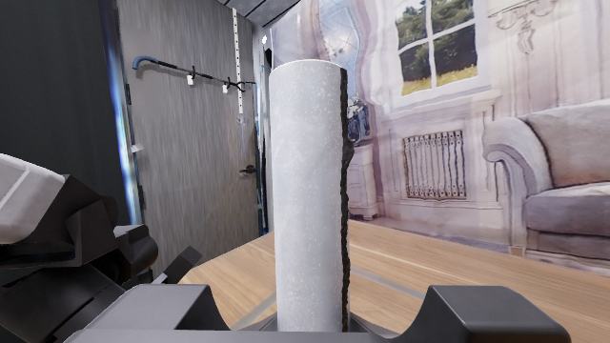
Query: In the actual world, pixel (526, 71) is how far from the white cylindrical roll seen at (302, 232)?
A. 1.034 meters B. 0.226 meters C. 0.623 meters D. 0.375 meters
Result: C.
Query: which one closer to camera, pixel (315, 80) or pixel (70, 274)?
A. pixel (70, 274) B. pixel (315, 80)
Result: B.
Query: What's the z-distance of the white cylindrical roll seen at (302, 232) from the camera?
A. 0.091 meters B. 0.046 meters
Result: A.
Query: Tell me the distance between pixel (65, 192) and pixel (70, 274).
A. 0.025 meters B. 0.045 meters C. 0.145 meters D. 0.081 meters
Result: D.
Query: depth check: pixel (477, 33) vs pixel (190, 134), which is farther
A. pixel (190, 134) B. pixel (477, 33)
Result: A.
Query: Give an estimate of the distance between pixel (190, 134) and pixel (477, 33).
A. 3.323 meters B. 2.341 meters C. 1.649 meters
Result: C.
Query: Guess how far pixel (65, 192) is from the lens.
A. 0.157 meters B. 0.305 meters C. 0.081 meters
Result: A.
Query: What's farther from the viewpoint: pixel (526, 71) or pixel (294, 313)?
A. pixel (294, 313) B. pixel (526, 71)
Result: B.
